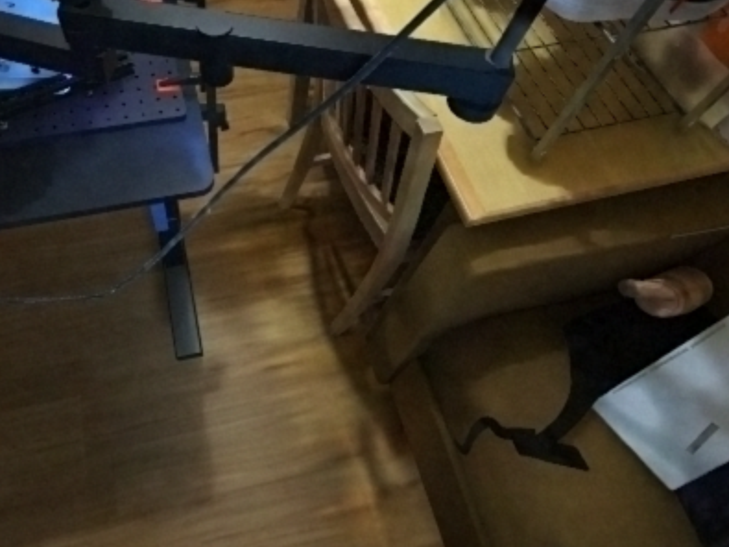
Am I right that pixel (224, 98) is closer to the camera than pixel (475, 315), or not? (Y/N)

N

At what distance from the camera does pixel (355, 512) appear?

1.41 metres

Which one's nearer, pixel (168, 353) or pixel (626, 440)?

pixel (626, 440)

